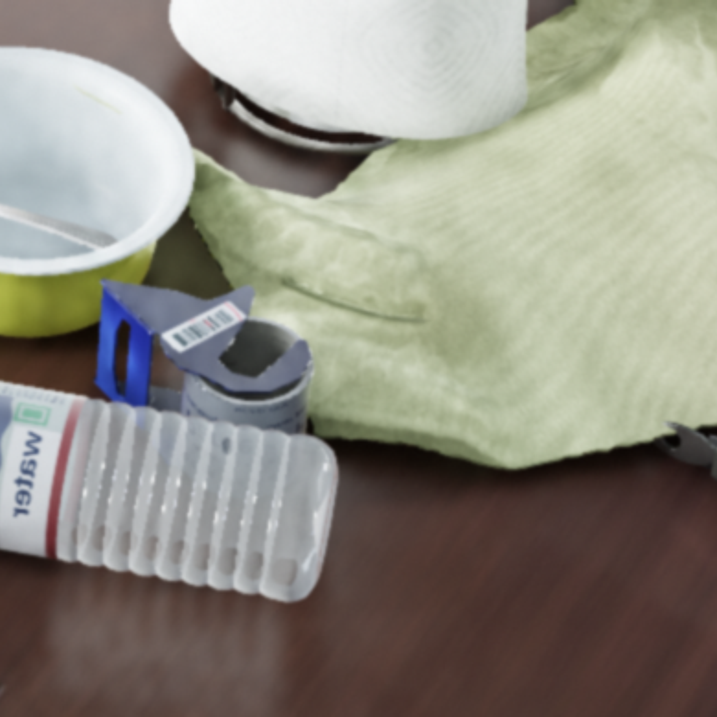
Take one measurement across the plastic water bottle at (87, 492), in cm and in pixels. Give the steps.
Physical size ≈ 6.2 cm
Endpoints: (76, 560), (104, 400)
Apparent size = √((104 - 76)² + (560 - 400)²) = 162 px
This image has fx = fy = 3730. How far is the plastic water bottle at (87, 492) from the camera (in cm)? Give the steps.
Distance from the camera = focal length × physical size / apparent size = 3730 × 6.2 / 162 = 142.8 cm
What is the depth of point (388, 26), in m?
1.553
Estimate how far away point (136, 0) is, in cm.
168.9
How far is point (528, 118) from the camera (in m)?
1.590
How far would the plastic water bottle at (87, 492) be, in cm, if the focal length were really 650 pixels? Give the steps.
Distance from the camera = focal length × physical size / apparent size = 650 × 6.2 / 162 = 24.9 cm
